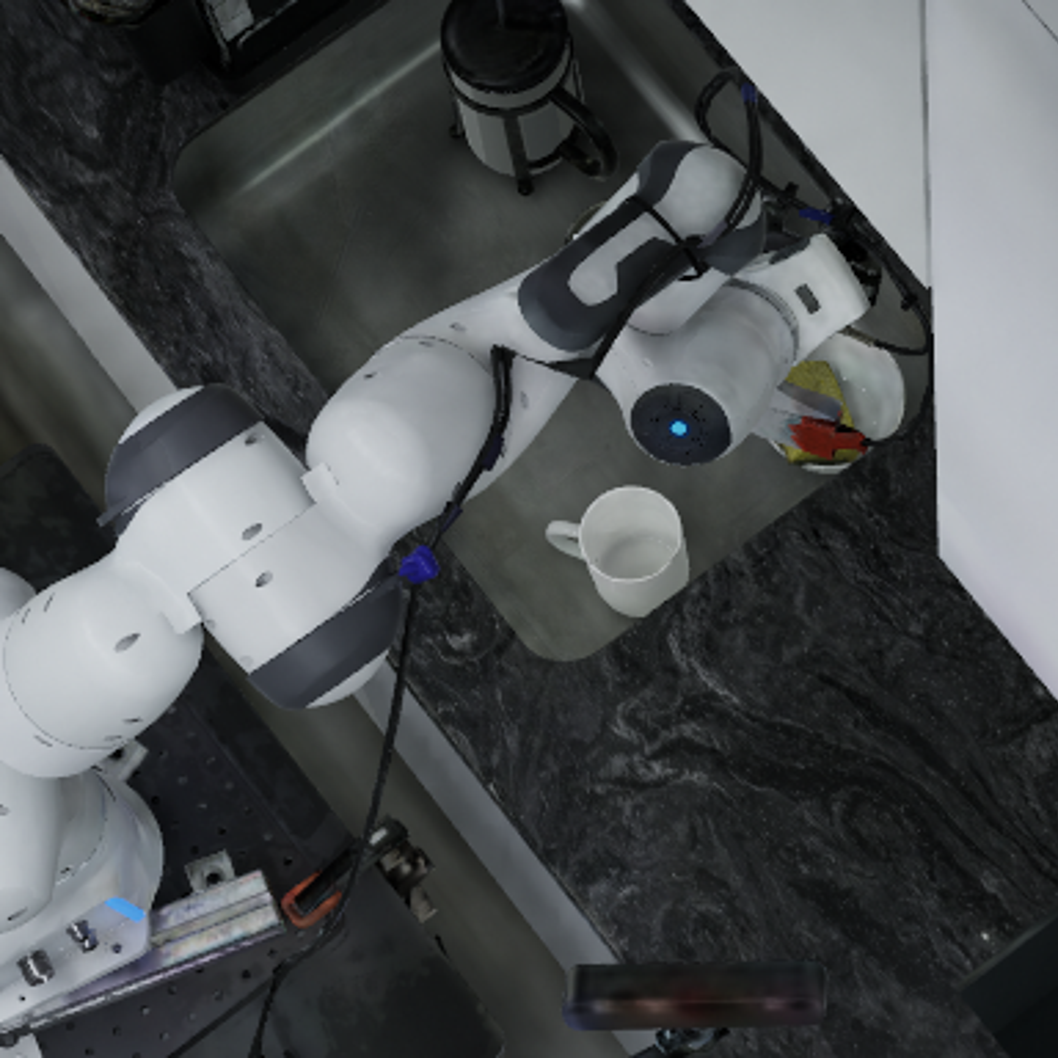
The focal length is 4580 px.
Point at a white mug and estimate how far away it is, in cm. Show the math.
Pixel: (626, 560)
Edge pixels: (592, 578), (670, 504)
Size in the image = sqrt((670 - 592)^2 + (578 - 504)^2) = 108 px
Actual size ≈ 8.4 cm
Distance from the camera = focal length * actual size / size in the image = 4580 * 8.4 / 108 = 356.2 cm
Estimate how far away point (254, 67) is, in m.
3.521
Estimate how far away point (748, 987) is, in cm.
302.6
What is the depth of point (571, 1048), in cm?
421.2
